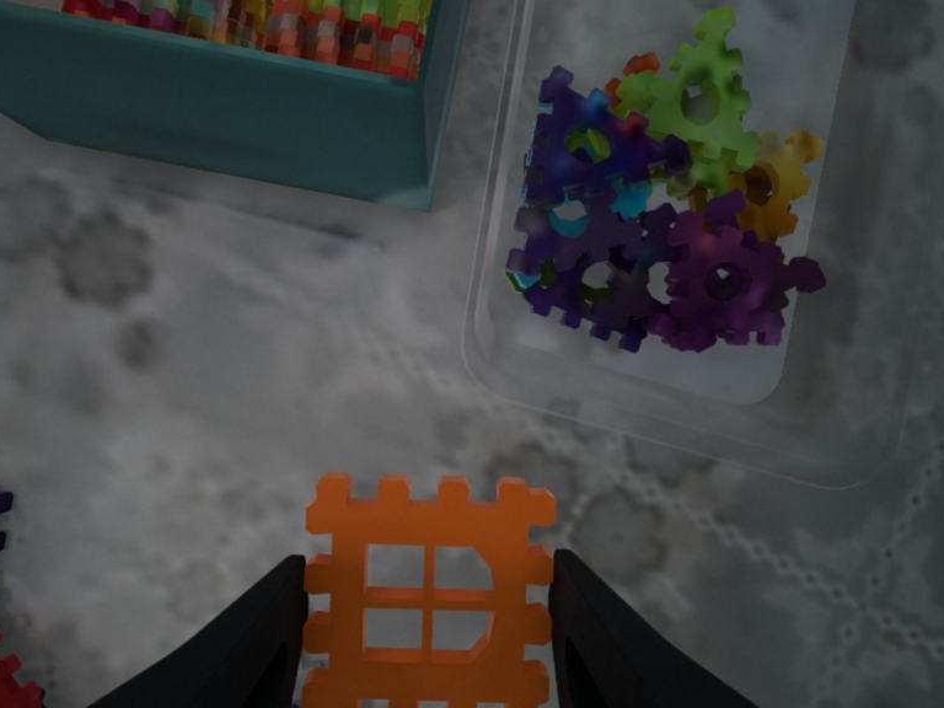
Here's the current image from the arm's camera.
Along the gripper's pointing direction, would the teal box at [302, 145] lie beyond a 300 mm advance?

No

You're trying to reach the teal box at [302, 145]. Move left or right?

Left

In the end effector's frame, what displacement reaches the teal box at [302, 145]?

42 mm left / 74 mm up / 103 mm forward

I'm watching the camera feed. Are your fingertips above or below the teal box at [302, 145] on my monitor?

Below

